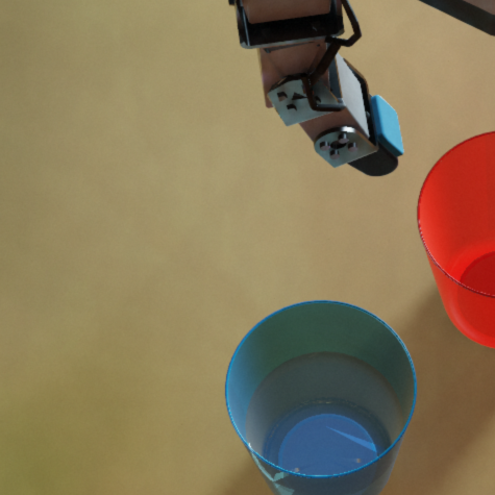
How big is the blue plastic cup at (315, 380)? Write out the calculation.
Actual span: about 8.9 cm
Edges: (274, 311), (381, 490)
Span in pixels = sqrt((381 - 274)^2 + (490 - 311)^2) = 209 px
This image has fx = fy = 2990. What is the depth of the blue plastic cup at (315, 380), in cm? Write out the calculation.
Distance = focal length * actual span / span in pixels = 2990 * 8.9 / 209 = 127.3 cm
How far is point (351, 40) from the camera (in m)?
1.076
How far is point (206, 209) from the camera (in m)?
1.337
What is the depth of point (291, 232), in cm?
133.2
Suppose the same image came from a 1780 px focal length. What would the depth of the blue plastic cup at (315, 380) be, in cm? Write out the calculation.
Distance = focal length * actual span / span in pixels = 1780 * 8.9 / 209 = 75.8 cm
